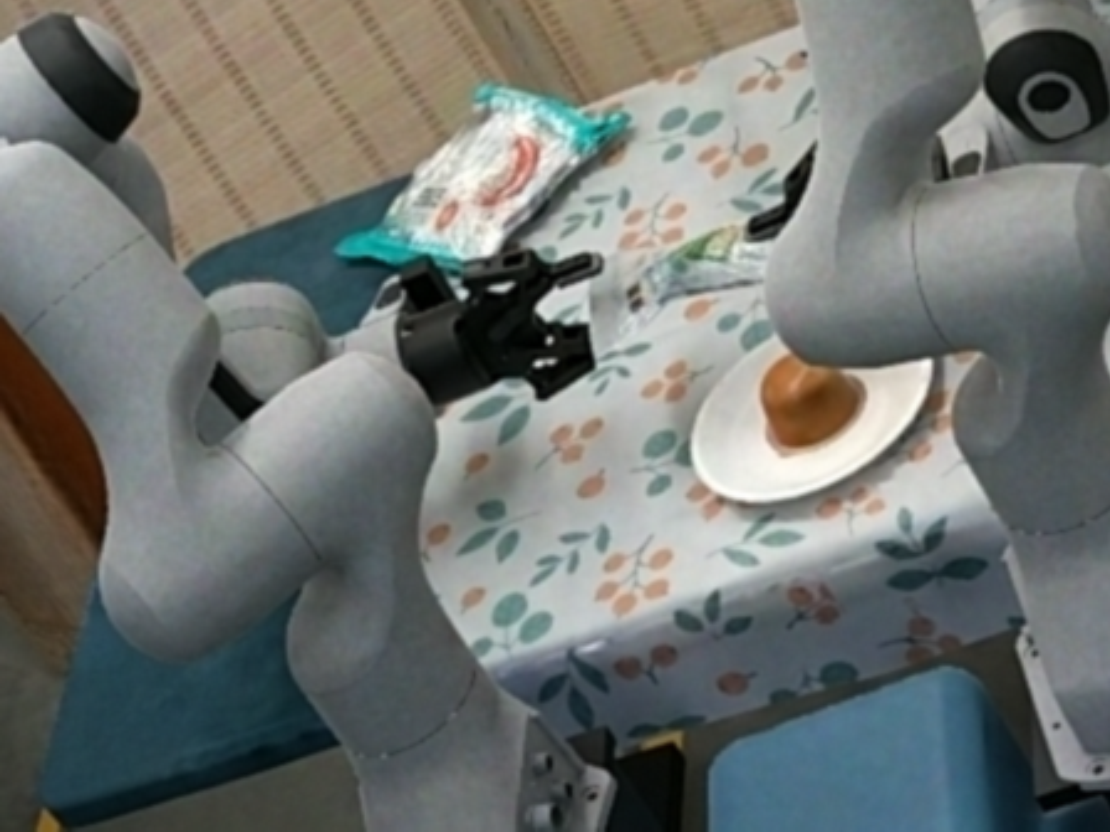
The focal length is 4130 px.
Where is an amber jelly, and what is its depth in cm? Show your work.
Position in the image: (806, 399)
Edges: (760, 396), (854, 424)
Apparent span = √((854 − 760)² + (424 − 396)²) = 98 px
Real span ≈ 7.4 cm
Depth = focal length × real span ÷ apparent span = 4130 × 7.4 ÷ 98 = 311.9 cm
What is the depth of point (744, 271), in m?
3.133
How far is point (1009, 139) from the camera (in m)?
3.068
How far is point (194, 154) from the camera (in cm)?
406.3
